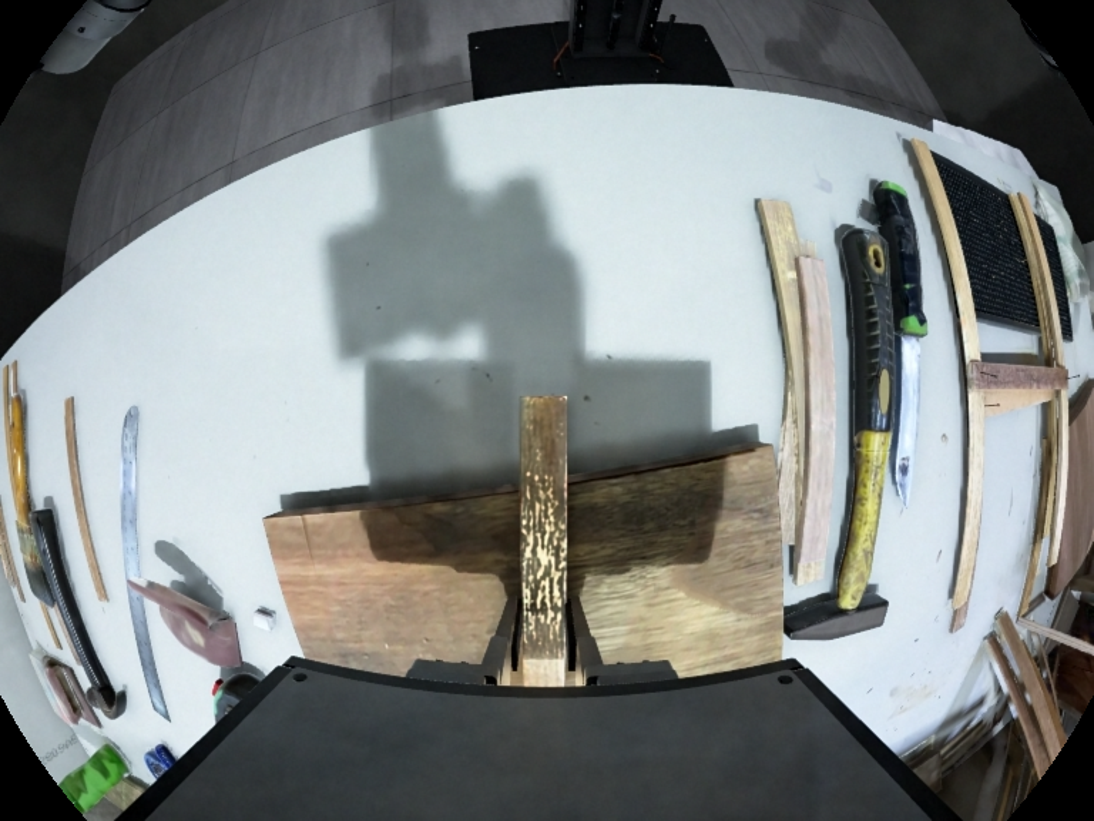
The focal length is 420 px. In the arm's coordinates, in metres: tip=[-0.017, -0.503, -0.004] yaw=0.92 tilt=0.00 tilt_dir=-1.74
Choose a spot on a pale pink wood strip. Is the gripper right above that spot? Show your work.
Pale pink wood strip: at (814, 473)
Going straight down, the gripper lands at: (543, 601)
Gap right in the image: about 0.150 m
Gap up in the image: about 0.059 m
Image right, in the arm's axes = (cos(yaw), sin(yaw)) = (cos(0.92), sin(0.92)) = (0.606, 0.796)
Image up, in the arm's axes = (-sin(yaw), cos(yaw)) = (-0.796, 0.606)
Move = gap right * image right + gap up * image up = 0.150 * (0.606, 0.796) + 0.059 * (-0.796, 0.606) = (0.044, 0.155) m
Goal = tip + move = (-0.017, -0.503) + (0.044, 0.155) = (0.027, -0.348) m
Length of the move = sqrt(0.044^2 + 0.155^2) = 0.161 m
Lined up (within 0.02 m)? 0.161 >= 0.02, so no
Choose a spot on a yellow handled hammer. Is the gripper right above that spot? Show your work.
Yellow handled hammer: at (876, 399)
Going straight down, the gripper lands at: (543, 601)
Gap right in the image: about 0.195 m
Gap up in the image: about 0.101 m
Image right, in the arm's axes = (cos(yaw), sin(yaw)) = (cos(0.92), sin(0.92)) = (0.606, 0.796)
Image up, in the arm's axes = (-sin(yaw), cos(yaw)) = (-0.796, 0.606)
Move = gap right * image right + gap up * image up = 0.195 * (0.606, 0.796) + 0.101 * (-0.796, 0.606) = (0.038, 0.216) m
Goal = tip + move = (-0.017, -0.503) + (0.038, 0.216) = (0.021, -0.287) m
Length of the move = sqrt(0.038^2 + 0.216^2) = 0.219 m
Lined up (within 0.02 m)? 0.219 >= 0.02, so no
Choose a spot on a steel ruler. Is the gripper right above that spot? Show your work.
Steel ruler: at (131, 453)
Going straight down, the gripper lands at: (543, 601)
Gap right in the image: about -0.325 m
Gap up in the image: about 0.062 m
Image right, in the arm's axes = (cos(yaw), sin(yaw)) = (cos(0.92), sin(0.92)) = (0.606, 0.796)
Image up, in the arm's axes = (-sin(yaw), cos(yaw)) = (-0.796, 0.606)
Move = gap right * image right + gap up * image up = -0.325 * (0.606, 0.796) + 0.062 * (-0.796, 0.606) = (-0.246, -0.221) m
Goal = tip + move = (-0.017, -0.503) + (-0.246, -0.221) = (-0.263, -0.724) m
Length of the move = sqrt((-0.246)^2 + (-0.221)^2) = 0.331 m
Lined up (within 0.02 m)? 0.331 >= 0.02, so no
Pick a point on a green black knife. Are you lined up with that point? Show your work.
Green black knife: at (905, 274)
Going straight down, the gripper lands at: (543, 601)
Gap right in the image: about 0.238 m
Gap up in the image: about 0.184 m
Image right, in the arm's axes = (cos(yaw), sin(yaw)) = (cos(0.92), sin(0.92)) = (0.606, 0.796)
Image up, in the arm's axes = (-sin(yaw), cos(yaw)) = (-0.796, 0.606)
Move = gap right * image right + gap up * image up = 0.238 * (0.606, 0.796) + 0.184 * (-0.796, 0.606) = (-0.002, 0.301) m
Goal = tip + move = (-0.017, -0.503) + (-0.002, 0.301) = (-0.019, -0.202) m
Length of the move = sqrt((-0.002)^2 + 0.301^2) = 0.301 m
Lined up (within 0.02 m)? 0.301 >= 0.02, so no
